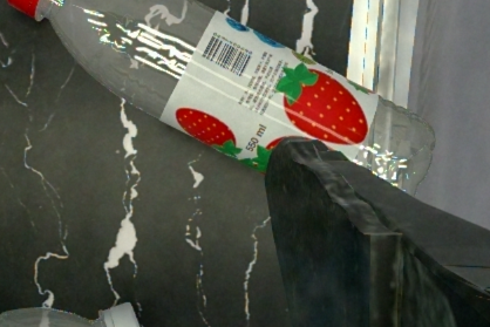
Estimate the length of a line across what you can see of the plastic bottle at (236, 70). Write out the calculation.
Actual size ≈ 6.3 cm
Edge pixels: (200, 141), (257, 31)
Apparent size = sqrt((257 - 200)^2 + (141 - 31)^2) = 124 px
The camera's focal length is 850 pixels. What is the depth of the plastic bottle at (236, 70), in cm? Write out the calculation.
Depth = focal length * actual size / apparent size = 850 * 6.3 / 124 = 43.2 cm
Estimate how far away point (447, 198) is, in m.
0.456
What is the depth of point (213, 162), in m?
0.473
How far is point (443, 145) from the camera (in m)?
0.468
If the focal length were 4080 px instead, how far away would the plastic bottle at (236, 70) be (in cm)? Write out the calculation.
Depth = focal length * actual size / apparent size = 4080 * 6.3 / 124 = 207.3 cm
